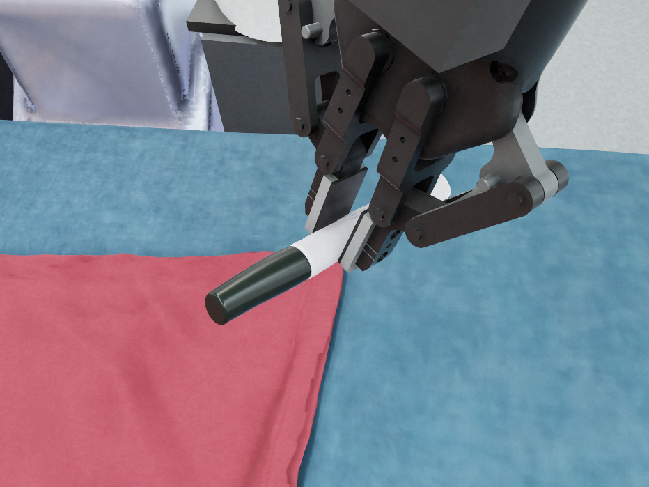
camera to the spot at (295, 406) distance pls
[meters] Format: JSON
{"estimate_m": 0.37}
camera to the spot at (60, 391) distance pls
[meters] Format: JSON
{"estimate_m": 0.38}
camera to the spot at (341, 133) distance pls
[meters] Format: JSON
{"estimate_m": 0.25}
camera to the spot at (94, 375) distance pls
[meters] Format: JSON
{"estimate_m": 0.39}
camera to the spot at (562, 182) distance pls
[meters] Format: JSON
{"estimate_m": 0.22}
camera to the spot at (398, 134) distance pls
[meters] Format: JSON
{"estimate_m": 0.23}
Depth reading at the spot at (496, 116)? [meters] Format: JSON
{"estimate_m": 0.20}
